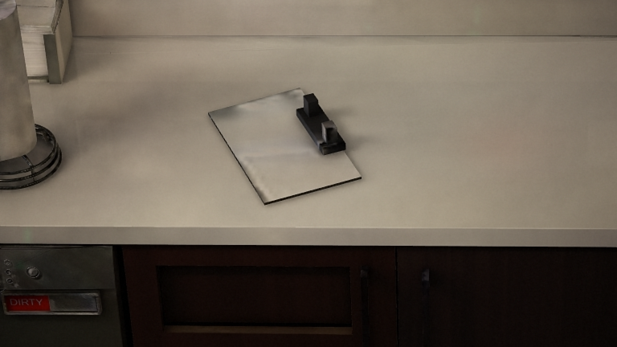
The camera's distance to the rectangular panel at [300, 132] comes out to 3.84m.
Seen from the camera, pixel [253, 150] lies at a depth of 3.81m.
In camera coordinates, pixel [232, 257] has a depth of 3.69m.
